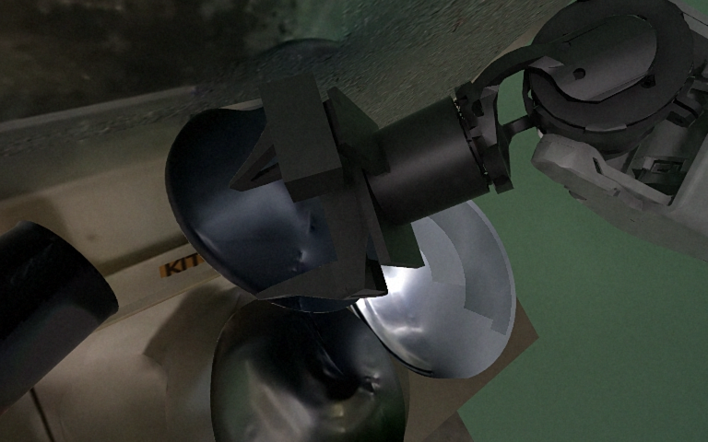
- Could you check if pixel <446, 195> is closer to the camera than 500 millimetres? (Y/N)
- Y
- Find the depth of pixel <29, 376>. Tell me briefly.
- By my estimate, pixel <29, 376> is 194 millimetres from the camera.
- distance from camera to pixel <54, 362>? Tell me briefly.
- Looking through the camera, pixel <54, 362> is about 207 millimetres away.
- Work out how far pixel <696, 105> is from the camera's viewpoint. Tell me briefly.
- The depth of pixel <696, 105> is 172 millimetres.
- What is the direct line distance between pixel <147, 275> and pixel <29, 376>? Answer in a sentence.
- Taking depth into account, pixel <147, 275> and pixel <29, 376> are 253 millimetres apart.
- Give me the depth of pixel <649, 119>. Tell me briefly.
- The range from the camera to pixel <649, 119> is 178 millimetres.
